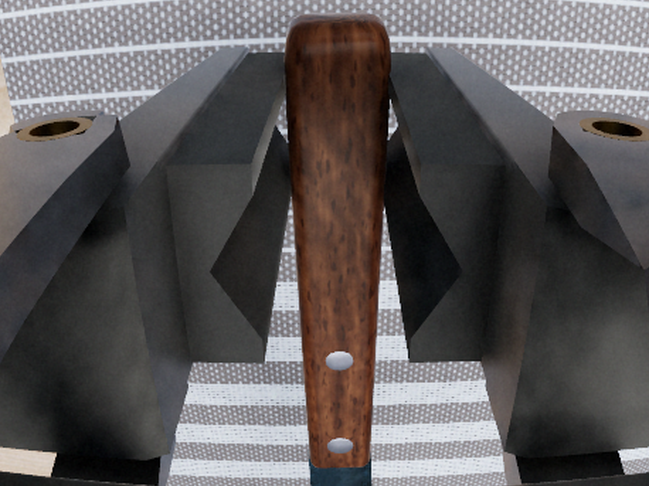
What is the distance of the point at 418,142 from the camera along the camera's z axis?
6.0cm

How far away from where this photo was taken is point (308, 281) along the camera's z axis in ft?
0.358

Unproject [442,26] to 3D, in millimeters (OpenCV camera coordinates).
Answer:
(29, -54, 155)

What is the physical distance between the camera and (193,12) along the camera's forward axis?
0.508 ft

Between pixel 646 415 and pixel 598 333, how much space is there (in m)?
0.012

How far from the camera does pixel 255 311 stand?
0.065 metres

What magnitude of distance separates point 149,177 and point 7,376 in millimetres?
21

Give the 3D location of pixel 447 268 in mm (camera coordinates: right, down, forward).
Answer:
(12, 3, 63)

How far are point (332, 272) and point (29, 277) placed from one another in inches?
3.11

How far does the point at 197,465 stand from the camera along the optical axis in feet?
0.840

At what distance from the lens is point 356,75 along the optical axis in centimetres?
8.7

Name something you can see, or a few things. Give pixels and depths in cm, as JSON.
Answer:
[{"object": "knife", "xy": [335, 241], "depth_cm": 10.4}]

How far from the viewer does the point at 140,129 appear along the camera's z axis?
6.2 centimetres

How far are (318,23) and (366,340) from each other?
0.190 ft

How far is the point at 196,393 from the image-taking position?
231 millimetres
